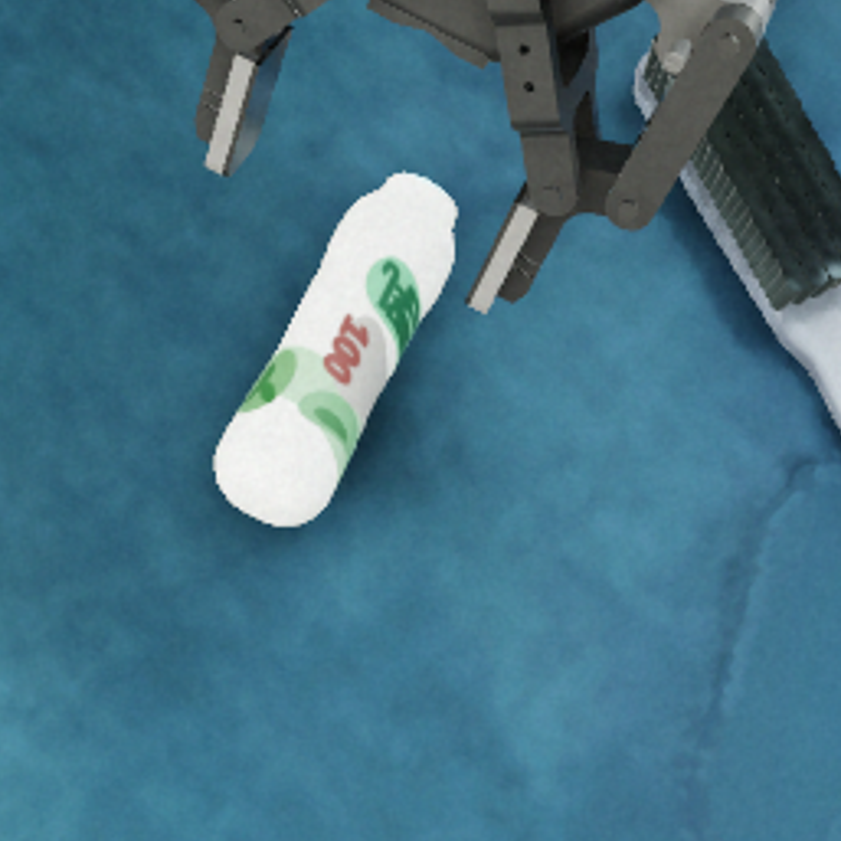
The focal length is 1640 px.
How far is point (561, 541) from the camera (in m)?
0.51
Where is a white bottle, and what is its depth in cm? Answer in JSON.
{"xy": [371, 260], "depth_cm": 47.4}
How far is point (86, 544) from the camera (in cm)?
49.6
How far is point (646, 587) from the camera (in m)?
0.51
